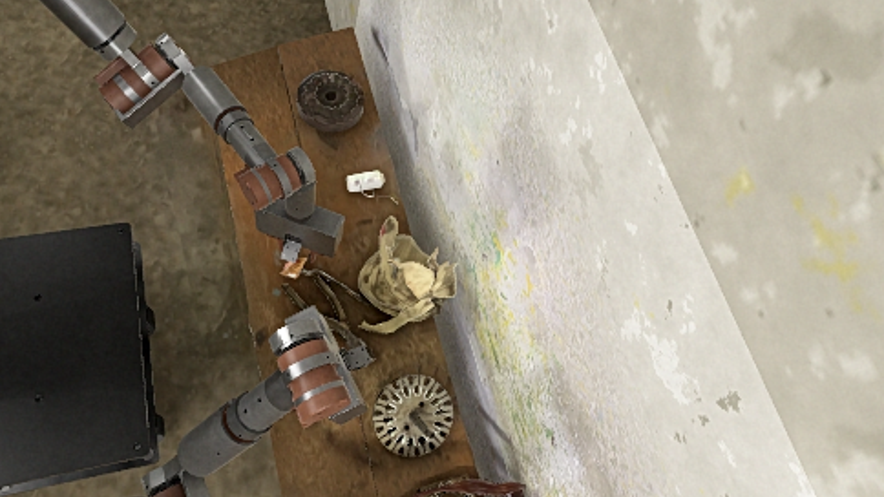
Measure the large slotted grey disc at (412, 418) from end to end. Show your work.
Physical size ≈ 13.9 cm
Edge pixels: (412, 375), (412, 456)
Apparent size = 456 - 375 = 81 px
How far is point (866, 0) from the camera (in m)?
0.460
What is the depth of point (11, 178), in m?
1.739
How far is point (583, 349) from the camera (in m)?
0.889
